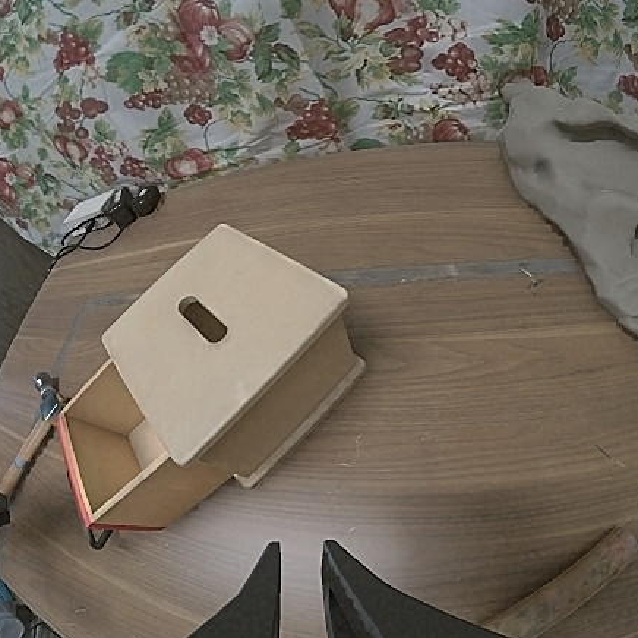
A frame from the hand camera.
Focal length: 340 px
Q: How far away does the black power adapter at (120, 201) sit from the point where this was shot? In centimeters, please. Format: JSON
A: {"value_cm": 52.6}
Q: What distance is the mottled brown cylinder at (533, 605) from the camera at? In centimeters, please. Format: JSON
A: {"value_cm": 14.4}
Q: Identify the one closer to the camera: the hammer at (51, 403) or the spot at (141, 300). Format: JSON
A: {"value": "spot at (141, 300)"}
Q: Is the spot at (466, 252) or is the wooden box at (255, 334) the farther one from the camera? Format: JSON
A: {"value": "spot at (466, 252)"}
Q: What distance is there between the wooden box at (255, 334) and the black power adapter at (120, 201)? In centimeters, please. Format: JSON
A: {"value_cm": 50.1}
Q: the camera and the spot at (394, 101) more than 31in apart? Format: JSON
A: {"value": false}
